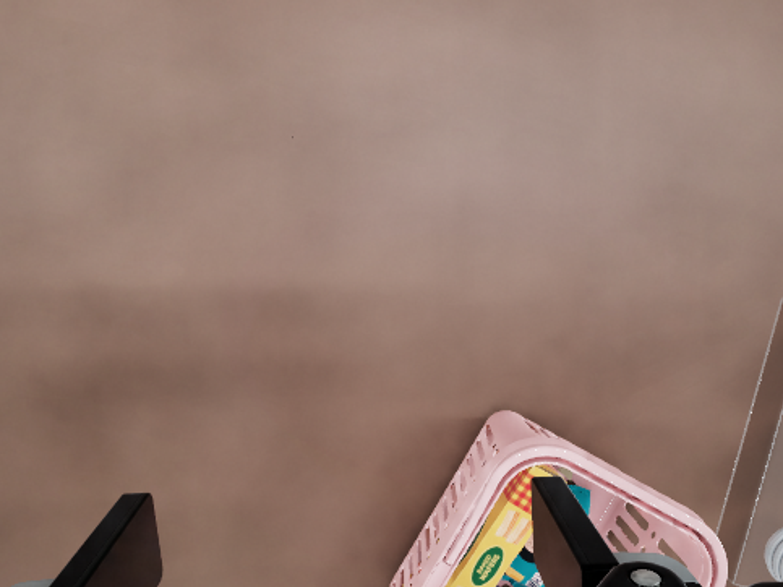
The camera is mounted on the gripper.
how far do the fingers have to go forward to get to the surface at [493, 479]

31.2 cm.

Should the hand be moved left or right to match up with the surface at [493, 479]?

Right.

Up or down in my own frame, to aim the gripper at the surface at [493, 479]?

Down.

